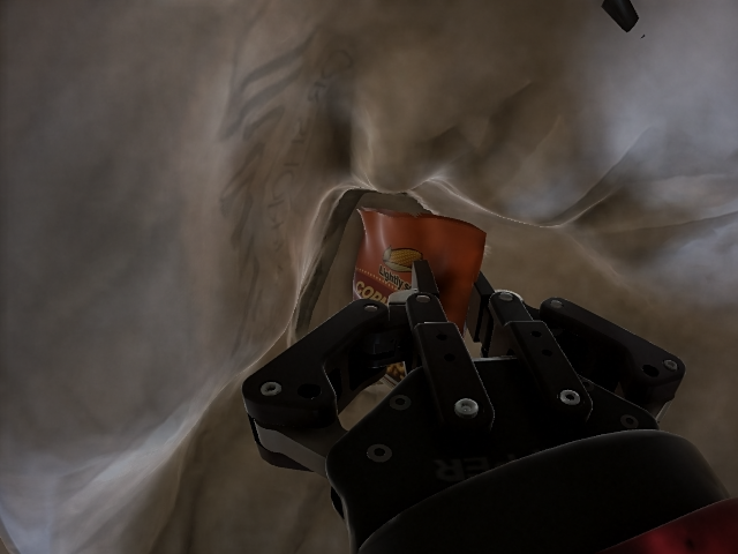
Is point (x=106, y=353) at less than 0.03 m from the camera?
no
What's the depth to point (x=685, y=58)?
approximately 0.054 m
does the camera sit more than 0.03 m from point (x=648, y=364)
yes
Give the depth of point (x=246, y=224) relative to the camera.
approximately 0.124 m
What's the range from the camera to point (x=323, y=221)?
approximately 0.227 m
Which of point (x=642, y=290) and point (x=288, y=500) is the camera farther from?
point (x=288, y=500)
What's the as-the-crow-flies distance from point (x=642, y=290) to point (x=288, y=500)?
approximately 0.186 m
